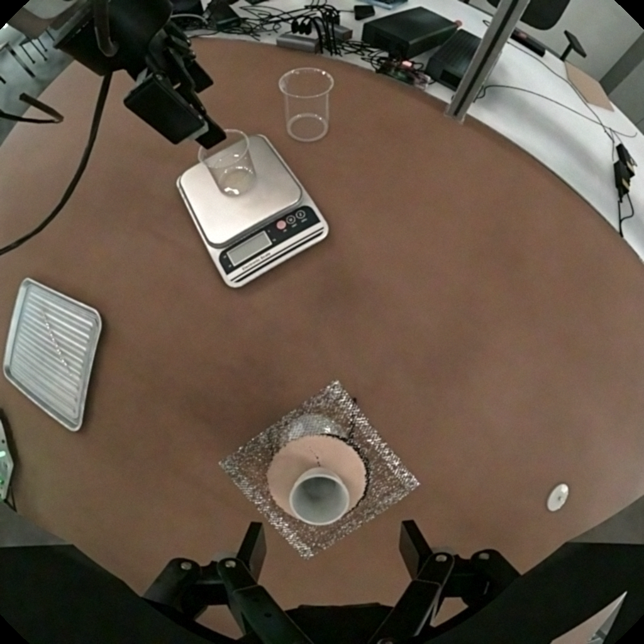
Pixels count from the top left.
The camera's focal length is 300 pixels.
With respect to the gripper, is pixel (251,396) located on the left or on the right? Left, as far as I can tell.
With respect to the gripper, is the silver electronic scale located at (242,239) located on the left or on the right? Left, as far as I can tell.
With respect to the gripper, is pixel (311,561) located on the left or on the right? Left, as far as I can tell.
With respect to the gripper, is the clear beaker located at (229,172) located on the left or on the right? Left, as far as I can tell.
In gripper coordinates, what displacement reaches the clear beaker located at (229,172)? You'd move 10.8 centimeters to the left, 30.5 centimeters up and 10.8 centimeters forward.
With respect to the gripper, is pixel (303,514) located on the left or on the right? Left, as far as I can tell.
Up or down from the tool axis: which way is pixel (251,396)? In the gripper's frame, the vertical direction toward pixel (251,396) is up.
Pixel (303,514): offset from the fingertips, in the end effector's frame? The hand-frame displacement from the fingertips to pixel (303,514) is 2.0 centimeters to the left, 1.5 centimeters down and 4.8 centimeters forward.
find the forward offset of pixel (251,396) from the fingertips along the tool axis Roughly 20.6 centimeters.
